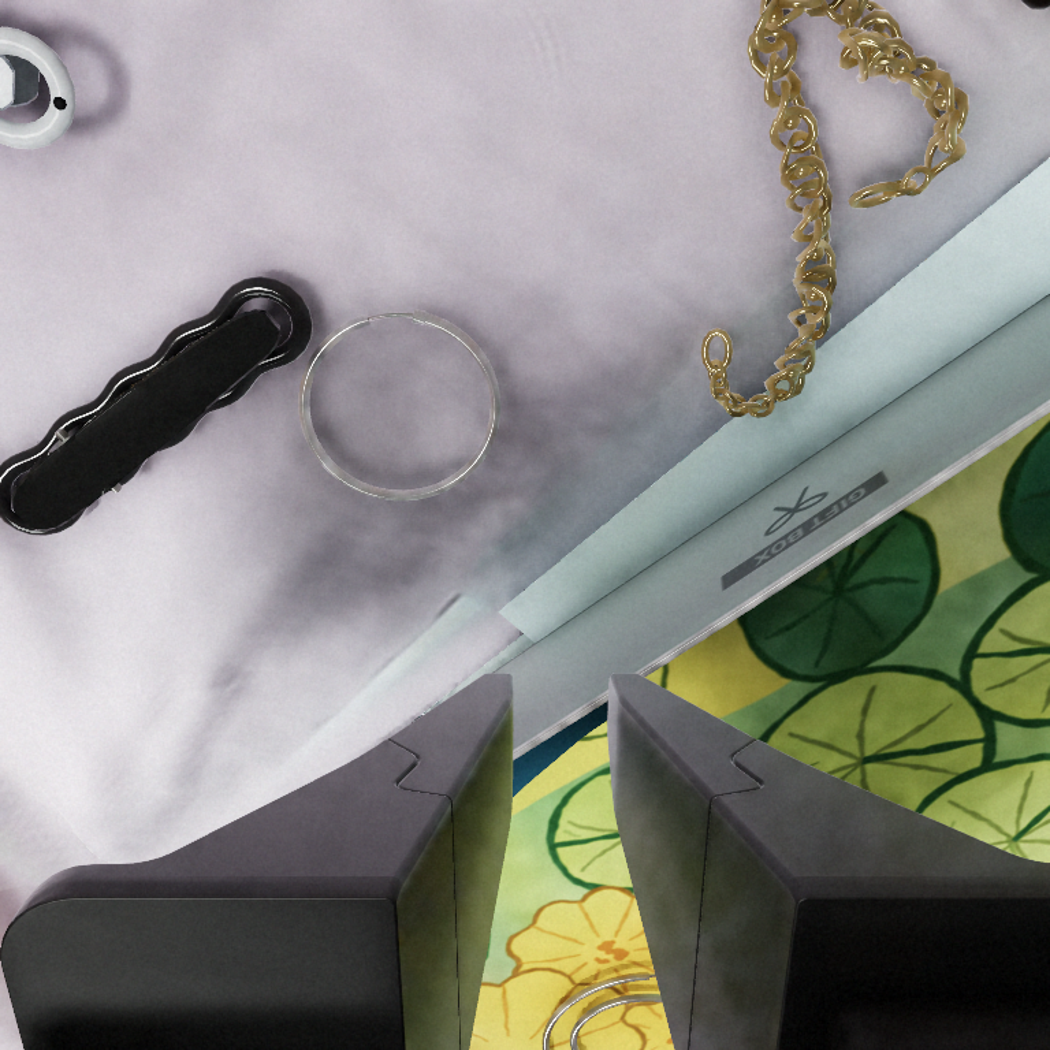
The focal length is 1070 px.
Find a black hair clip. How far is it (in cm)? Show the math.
Position in the image: (196, 380)
Edges: (122, 369), (178, 444)
Apparent size = sqrt((178 - 122)^2 + (444 - 369)^2) = 94 px
Real size ≈ 1.5 cm
Depth = focal length * real size / apparent size = 1070 * 1.5 / 94 = 17.1 cm
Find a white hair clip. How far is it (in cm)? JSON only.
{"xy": [14, 84], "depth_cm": 14.2}
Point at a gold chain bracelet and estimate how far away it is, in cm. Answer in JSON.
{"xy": [885, 51], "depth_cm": 14.5}
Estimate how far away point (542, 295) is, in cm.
17.3
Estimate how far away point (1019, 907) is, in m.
0.07
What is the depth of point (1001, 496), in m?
0.19
